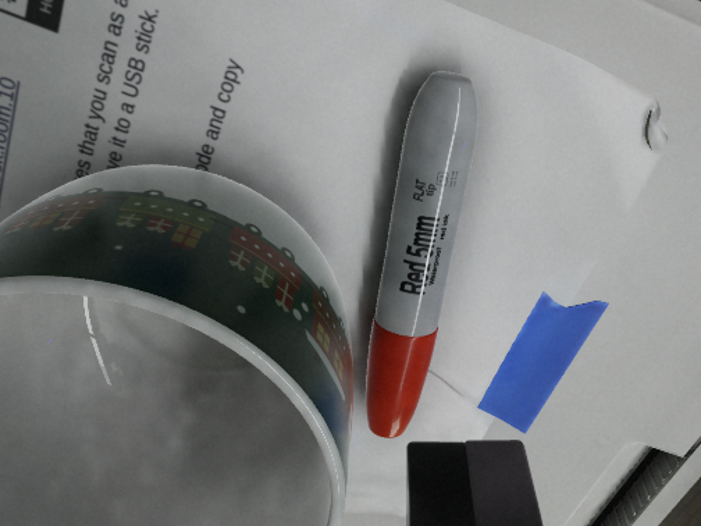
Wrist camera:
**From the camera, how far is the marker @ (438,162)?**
about 206 millimetres

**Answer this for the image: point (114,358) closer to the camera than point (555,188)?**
no

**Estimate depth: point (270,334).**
about 161 millimetres

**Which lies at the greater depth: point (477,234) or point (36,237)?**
point (477,234)

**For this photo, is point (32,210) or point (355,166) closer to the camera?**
point (32,210)

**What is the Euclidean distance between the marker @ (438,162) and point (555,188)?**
about 46 millimetres

